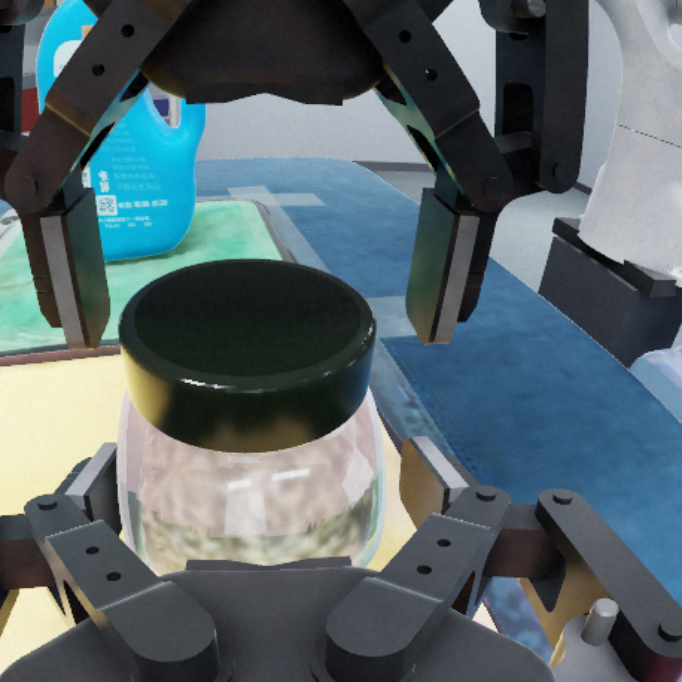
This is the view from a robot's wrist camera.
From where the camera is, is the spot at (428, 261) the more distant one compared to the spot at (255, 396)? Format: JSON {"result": true}
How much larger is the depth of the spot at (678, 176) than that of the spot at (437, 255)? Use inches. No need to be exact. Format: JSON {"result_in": 11}
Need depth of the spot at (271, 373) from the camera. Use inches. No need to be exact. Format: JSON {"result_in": 4}
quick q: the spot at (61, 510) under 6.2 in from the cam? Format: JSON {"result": true}
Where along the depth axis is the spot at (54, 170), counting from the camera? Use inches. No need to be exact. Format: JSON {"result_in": 3}
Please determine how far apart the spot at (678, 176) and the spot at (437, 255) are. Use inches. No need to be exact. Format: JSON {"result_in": 18}
